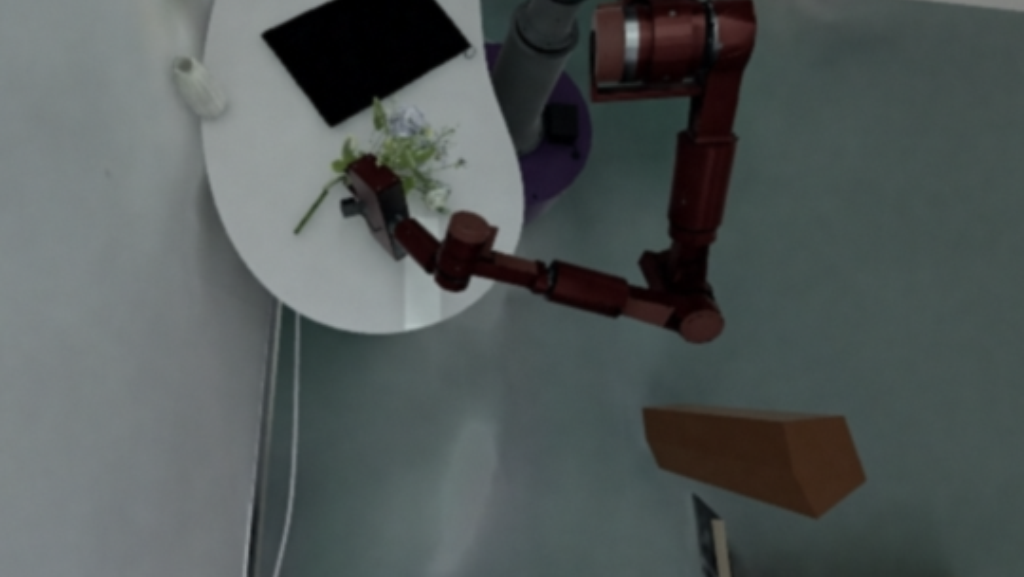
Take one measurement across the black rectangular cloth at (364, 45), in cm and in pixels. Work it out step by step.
Real size ≈ 35.0 cm
Endpoints: (295, 81), (441, 7)
Apparent size = √((441 - 295)² + (81 - 7)²) = 164 px
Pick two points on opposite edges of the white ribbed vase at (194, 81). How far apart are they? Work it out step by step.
Real size ≈ 11.9 cm
Endpoints: (178, 57), (217, 115)
Apparent size = √((217 - 178)² + (115 - 57)²) = 70 px
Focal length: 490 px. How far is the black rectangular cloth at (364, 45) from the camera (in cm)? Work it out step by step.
Distance = focal length · real size / apparent size = 490 · 35.0 / 164 = 104.6 cm
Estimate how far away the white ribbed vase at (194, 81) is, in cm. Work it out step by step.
Distance = focal length · real size / apparent size = 490 · 11.9 / 70 = 83.3 cm
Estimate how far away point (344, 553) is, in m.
1.39
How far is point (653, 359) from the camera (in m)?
1.68
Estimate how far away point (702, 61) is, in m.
0.56
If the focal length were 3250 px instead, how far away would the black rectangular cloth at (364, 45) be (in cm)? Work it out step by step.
Distance = focal length · real size / apparent size = 3250 · 35.0 / 164 = 693.6 cm
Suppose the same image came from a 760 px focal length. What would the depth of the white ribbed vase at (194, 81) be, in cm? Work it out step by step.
Distance = focal length · real size / apparent size = 760 · 11.9 / 70 = 129.2 cm
